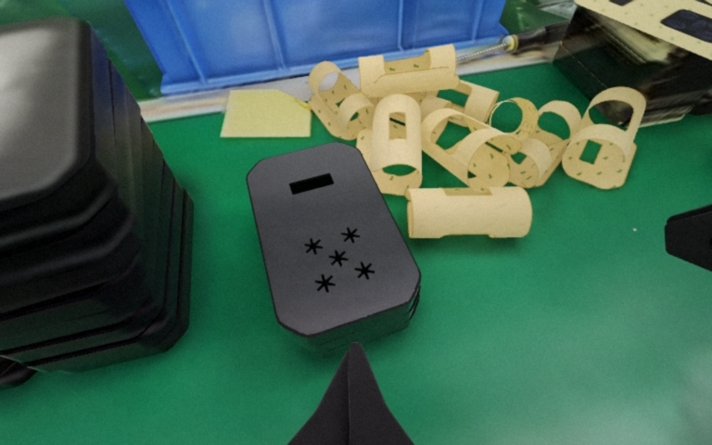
Could you work out the distance between the black handled screwdriver at (554, 36) and the black case at (330, 216)?
Answer:
They're about 16.4 inches apart.
What's the camera's distance to the black handled screwdriver at (554, 36)?
Answer:
17.5 inches or so.
Okay, how far behind the black case at (330, 216) does the spot at (333, 2) sit?
Answer:
It's 5.9 inches deeper.
How much distance separates the camera from the spot at (343, 435)?
Answer:
About 2.6 inches from the camera.
